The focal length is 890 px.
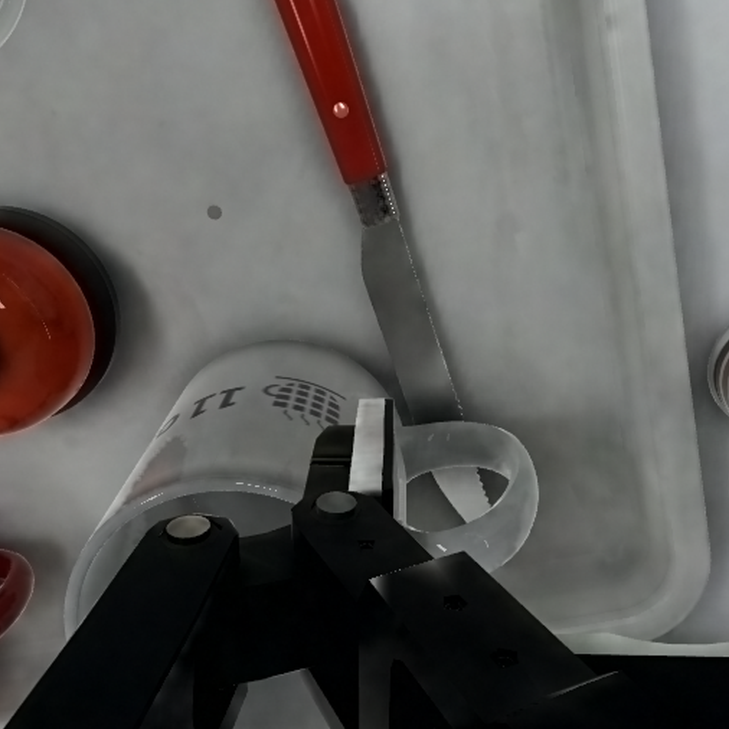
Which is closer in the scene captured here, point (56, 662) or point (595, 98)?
point (56, 662)

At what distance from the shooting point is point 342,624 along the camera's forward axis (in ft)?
0.386

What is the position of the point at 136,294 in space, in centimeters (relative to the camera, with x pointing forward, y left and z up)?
(28.9, 7.4, 2.3)

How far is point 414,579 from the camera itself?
9.5 cm

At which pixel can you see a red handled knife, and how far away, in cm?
[365, 163], 26.1 cm

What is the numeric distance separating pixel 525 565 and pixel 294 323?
0.391 feet

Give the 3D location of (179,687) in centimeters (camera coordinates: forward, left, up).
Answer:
(9.6, 1.9, -3.4)

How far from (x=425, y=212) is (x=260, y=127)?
57 mm

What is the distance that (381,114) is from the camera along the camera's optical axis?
0.265 m

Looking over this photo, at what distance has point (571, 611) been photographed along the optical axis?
30.3cm

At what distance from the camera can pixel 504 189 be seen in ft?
0.892

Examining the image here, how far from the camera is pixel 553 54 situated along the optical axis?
0.841ft

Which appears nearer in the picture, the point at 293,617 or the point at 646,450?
the point at 293,617

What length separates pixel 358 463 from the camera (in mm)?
135

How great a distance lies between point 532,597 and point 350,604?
22.5 centimetres

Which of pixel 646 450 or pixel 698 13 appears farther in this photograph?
pixel 646 450

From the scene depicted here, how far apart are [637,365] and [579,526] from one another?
69 millimetres

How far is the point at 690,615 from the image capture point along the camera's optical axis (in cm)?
32.9
